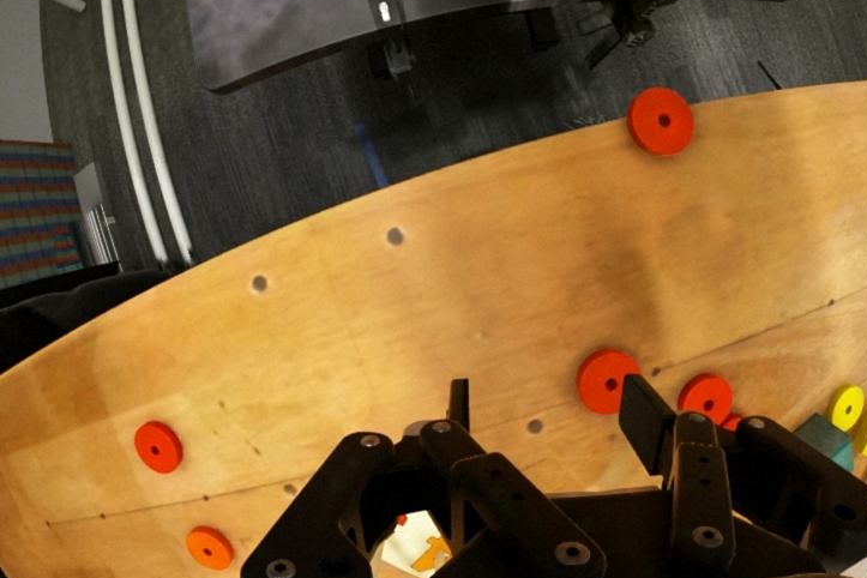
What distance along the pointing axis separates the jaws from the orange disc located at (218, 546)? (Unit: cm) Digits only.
6.1
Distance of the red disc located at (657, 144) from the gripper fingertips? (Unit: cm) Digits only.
14.5
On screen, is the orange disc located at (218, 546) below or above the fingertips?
below
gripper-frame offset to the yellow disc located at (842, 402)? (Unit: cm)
right: 24.4, down: 5.1, forward: 7.2
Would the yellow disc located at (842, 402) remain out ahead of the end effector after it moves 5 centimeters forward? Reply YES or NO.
YES
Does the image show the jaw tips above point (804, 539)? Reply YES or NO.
YES
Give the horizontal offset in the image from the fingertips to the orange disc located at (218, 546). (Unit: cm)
left: 20.4
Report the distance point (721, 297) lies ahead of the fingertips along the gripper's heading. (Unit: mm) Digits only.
82
